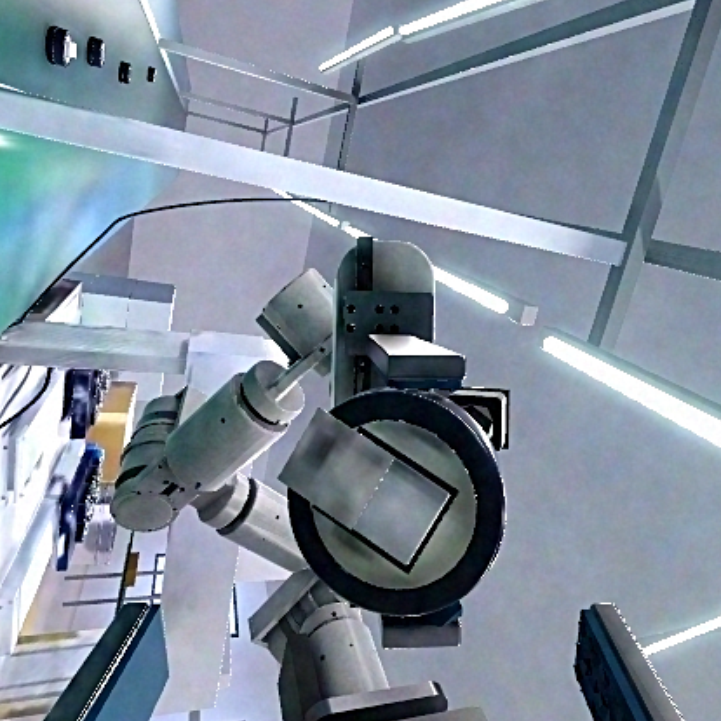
depth of the grey metal post @ <25, 108>
(A) 30.6 centimetres
(B) 49.8 centimetres
Answer: B
Of the point at <23, 155> and the point at <469, 545>, which one is farther from the camera?
(A) the point at <23, 155>
(B) the point at <469, 545>
Answer: A
Determine whether the point at <415, 192> is located at a distance greater than 100 centimetres from the camera.
(A) No
(B) Yes
Answer: A
Does the point at <204, 333> appear deeper in the image than the point at <481, 232>?
(A) No
(B) Yes
Answer: B
Tell me how far into the scene the point at <117, 519> sits, measured from the camera.
(A) 54.0 centimetres
(B) 38.3 centimetres
(C) 27.2 centimetres
Answer: A
